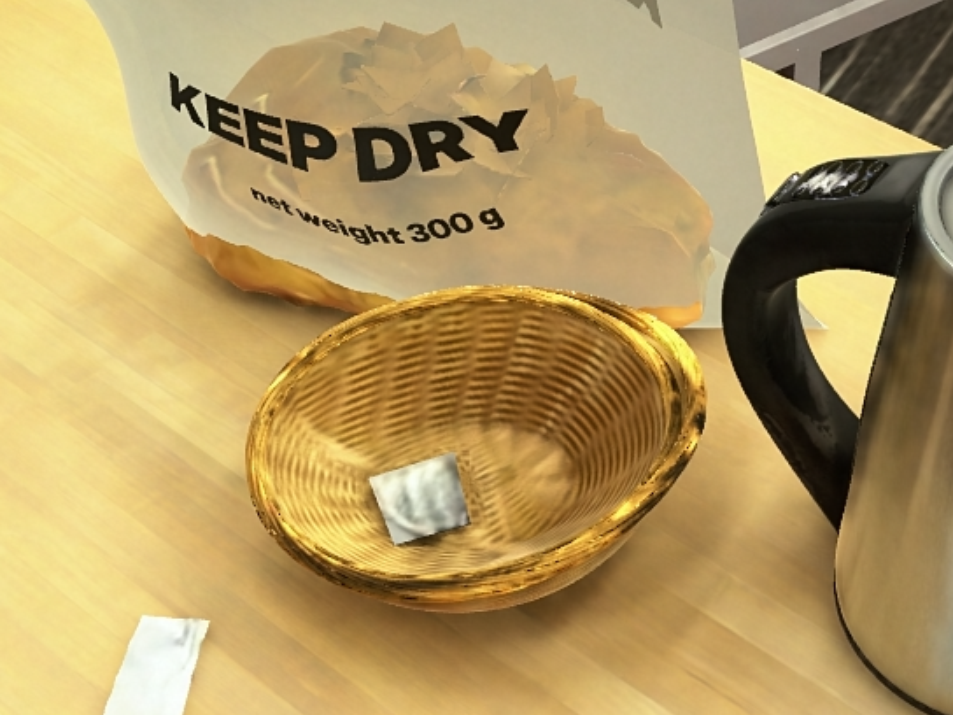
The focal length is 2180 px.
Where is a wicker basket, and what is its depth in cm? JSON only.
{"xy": [479, 382], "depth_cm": 102.6}
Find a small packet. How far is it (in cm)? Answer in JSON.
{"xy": [438, 498], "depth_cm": 98.6}
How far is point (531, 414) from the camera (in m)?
1.01
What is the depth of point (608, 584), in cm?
98.5
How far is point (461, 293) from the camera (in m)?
1.02
